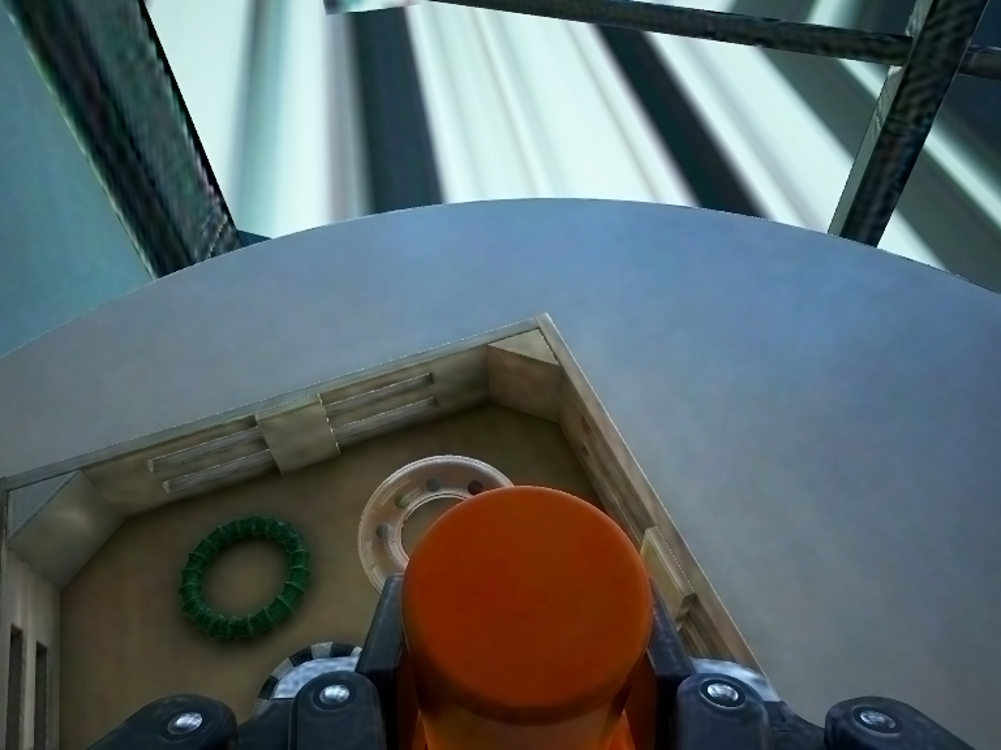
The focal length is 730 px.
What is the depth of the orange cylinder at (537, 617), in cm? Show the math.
Physical span ≈ 3.8 cm
Edge pixels: (401, 617), (652, 617)
Apparent span = 652 − 401 = 251 px
Depth = focal length × physical span / apparent span = 730 × 3.8 / 251 = 11.1 cm
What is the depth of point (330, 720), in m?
0.095
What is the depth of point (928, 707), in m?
0.314
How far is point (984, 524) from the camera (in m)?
0.367
